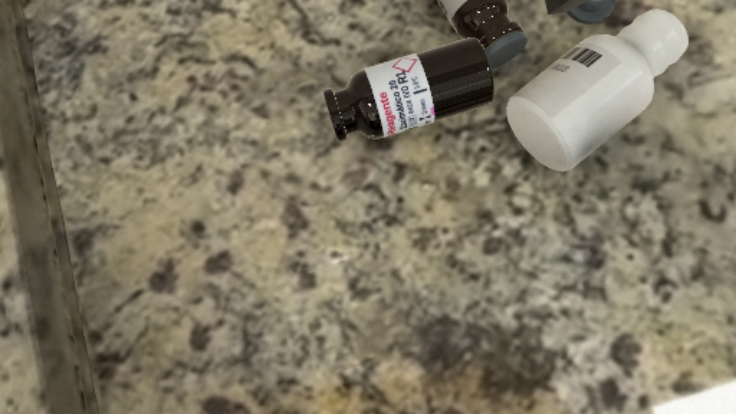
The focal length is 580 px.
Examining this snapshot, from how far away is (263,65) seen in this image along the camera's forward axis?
23.0cm

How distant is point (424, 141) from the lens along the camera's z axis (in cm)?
22.0

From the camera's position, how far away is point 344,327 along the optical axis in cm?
20.7

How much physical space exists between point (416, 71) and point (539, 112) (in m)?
0.044

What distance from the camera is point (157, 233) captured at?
0.716 feet

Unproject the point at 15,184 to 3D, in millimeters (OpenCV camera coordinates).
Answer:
(-126, -8, 206)

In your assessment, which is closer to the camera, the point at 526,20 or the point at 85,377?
the point at 85,377

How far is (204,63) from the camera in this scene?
23.2 centimetres

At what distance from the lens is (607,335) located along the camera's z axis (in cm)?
20.1

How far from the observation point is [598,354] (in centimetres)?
20.0

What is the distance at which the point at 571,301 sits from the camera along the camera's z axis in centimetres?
20.4

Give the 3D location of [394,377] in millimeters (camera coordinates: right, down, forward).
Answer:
(9, 60, 202)

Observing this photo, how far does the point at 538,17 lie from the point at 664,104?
0.058 meters

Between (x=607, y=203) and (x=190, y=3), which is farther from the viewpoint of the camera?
(x=190, y=3)

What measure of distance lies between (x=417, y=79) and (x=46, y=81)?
0.152 meters

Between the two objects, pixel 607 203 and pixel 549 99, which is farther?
pixel 607 203

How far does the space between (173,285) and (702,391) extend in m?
0.189
